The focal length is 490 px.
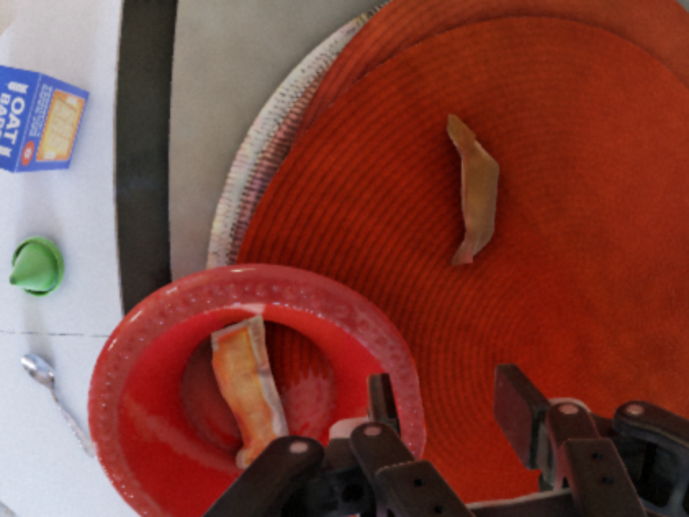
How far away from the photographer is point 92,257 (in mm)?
511

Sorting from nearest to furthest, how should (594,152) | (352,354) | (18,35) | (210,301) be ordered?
(210,301) < (352,354) < (594,152) < (18,35)

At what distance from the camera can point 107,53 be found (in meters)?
0.470

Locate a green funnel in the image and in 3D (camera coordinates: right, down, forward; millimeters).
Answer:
(41, 256), at (-338, -3, 476)

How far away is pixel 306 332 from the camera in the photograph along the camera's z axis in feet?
0.760

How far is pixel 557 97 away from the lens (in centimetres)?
23.4

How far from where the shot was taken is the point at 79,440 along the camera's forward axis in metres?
0.545

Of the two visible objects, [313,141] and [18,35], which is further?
[18,35]

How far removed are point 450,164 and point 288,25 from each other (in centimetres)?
10.6

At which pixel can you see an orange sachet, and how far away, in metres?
(256, 396), 0.227 metres

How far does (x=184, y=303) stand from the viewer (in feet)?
0.581

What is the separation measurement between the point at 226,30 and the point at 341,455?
7.76 inches

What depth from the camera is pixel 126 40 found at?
21.1cm

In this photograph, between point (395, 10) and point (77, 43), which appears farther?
point (77, 43)

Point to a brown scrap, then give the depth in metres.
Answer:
[483,164], 0.216 metres

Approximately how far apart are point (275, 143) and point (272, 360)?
0.344ft

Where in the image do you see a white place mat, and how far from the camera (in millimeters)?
[238,166], 226 millimeters

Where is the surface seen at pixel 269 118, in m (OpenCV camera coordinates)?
(-0.036, -0.066, 0.224)

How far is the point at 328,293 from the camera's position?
187mm

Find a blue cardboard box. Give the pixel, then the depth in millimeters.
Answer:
[17, 112], 347 millimeters

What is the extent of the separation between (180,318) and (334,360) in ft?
0.280

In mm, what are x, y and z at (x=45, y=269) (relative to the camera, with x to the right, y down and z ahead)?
(-333, 11, 475)
